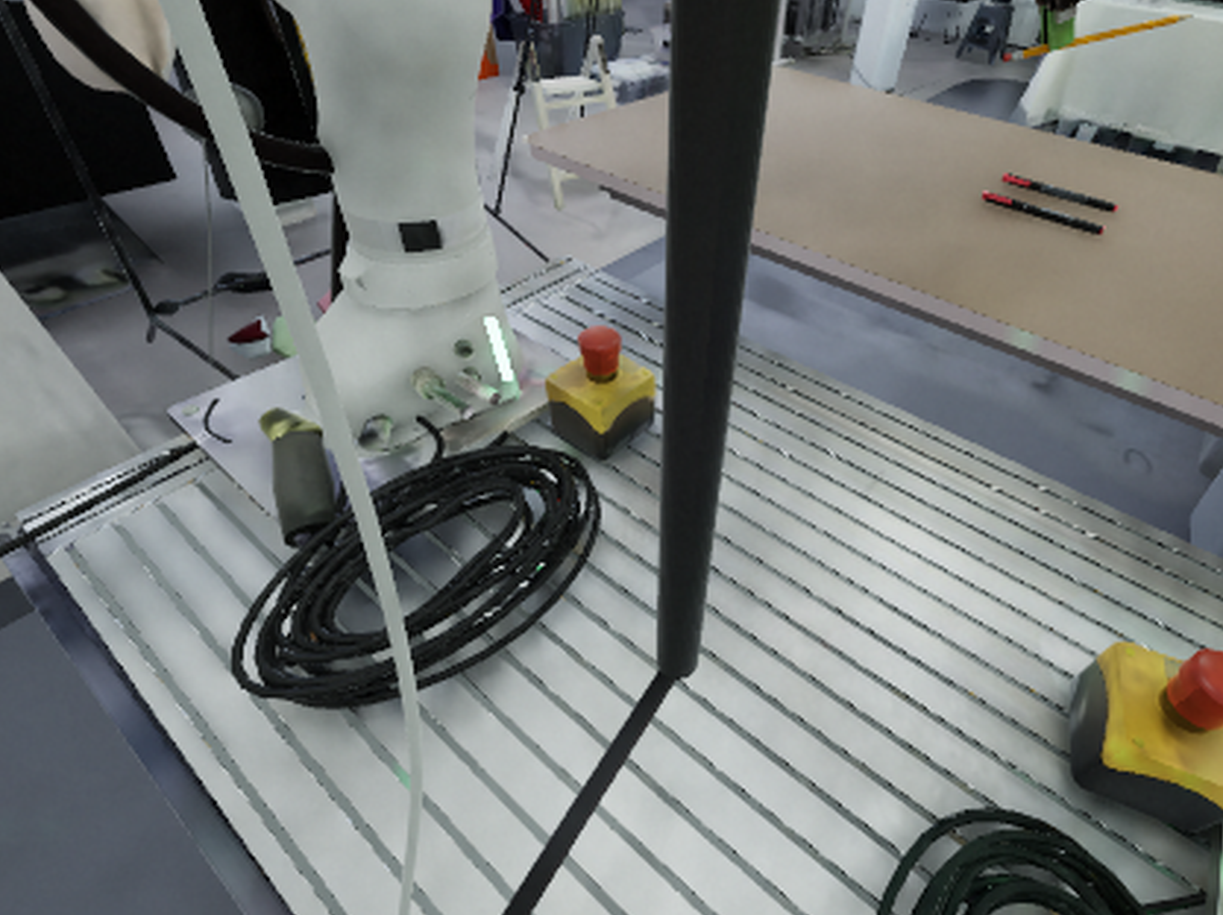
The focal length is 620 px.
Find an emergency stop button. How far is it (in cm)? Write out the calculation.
Location: (1180, 740)
Edge pixels: (1166, 823), (1171, 657)
Size in pixels = √((1171 − 1166)² + (823 − 657)²) = 166 px
Physical size ≈ 9.7 cm
Depth = focal length × physical size ÷ size in pixels = 620 × 9.7 ÷ 166 = 36.2 cm
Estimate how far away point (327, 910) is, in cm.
32.4
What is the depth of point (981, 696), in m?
0.429
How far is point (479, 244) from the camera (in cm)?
53.1
